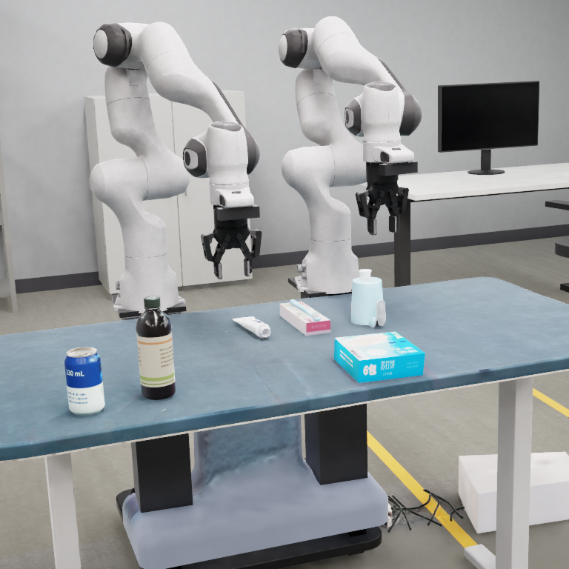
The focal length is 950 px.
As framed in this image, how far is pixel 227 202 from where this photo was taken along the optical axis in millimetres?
2026

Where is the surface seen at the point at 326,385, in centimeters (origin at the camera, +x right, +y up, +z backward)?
(8.1, -19.7, -184.1)

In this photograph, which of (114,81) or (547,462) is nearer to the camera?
(114,81)

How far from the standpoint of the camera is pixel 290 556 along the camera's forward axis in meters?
2.546

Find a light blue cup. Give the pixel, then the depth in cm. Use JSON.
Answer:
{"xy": [368, 307], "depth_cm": 223.0}

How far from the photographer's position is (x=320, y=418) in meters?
2.594

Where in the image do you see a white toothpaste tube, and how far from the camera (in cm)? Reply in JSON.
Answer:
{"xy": [263, 330], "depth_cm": 216.4}

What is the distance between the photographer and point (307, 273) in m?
2.553

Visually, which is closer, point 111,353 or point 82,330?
point 111,353

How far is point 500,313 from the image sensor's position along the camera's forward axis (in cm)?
230.9

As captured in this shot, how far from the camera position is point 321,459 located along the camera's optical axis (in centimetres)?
262.3

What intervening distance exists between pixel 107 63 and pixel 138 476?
1058mm

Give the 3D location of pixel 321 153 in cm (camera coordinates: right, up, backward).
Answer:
(9.8, 34.1, -246.8)

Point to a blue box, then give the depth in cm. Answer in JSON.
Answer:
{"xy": [406, 361], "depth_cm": 186.0}

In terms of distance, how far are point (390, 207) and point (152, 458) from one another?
0.910 metres

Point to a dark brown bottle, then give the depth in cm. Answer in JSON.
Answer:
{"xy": [153, 359], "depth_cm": 176.8}

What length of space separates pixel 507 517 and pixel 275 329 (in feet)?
2.584

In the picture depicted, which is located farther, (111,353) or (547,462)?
(547,462)

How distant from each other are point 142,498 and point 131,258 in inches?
25.35

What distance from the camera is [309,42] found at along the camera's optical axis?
2482 mm

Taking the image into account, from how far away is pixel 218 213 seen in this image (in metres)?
2.039
